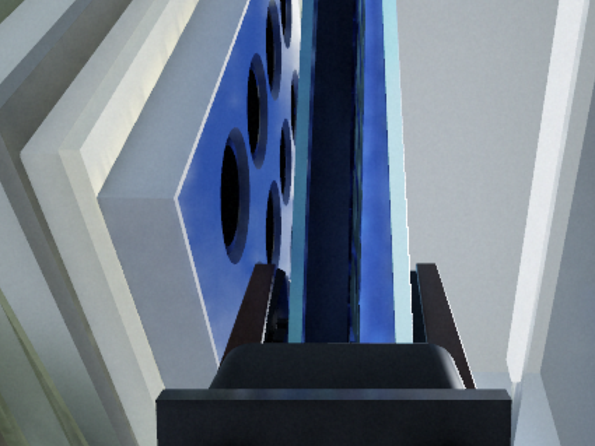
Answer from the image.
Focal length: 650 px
<question>Please identify which of pixel 21,84 and the blue board at pixel 347,20 is nearest the camera. Reply in plain English.</question>
<answer>The blue board at pixel 347,20 is nearer the lens.</answer>
<question>Please identify which of pixel 284,77 and pixel 318,130 is nearest the camera. Reply in plain English.</question>
<answer>Pixel 318,130 is nearer the lens.</answer>
<question>Please identify which of pixel 458,353 and pixel 6,181 is nearest the camera. Reply in plain English.</question>
<answer>Pixel 458,353 is nearer the lens.</answer>
<question>Please identify which of pixel 310,48 and pixel 14,369 is nearest the camera. Reply in plain English.</question>
<answer>Pixel 310,48 is nearer the lens.</answer>
<question>Measure the straight-line distance from pixel 21,84 to the blue board at pixel 347,20. Roughly is fine. Reply in plain English.</question>
<answer>About 0.09 m.</answer>
<question>Could you work out the distance between pixel 310,48 and pixel 6,181? Roughly is fine. Reply in plain English.</question>
<answer>Roughly 0.10 m.</answer>
<question>Report the point-to-point distance between pixel 318,130 and pixel 458,353. Roughly is fine. Reply in plain English.</question>
<answer>Looks like 0.05 m.</answer>
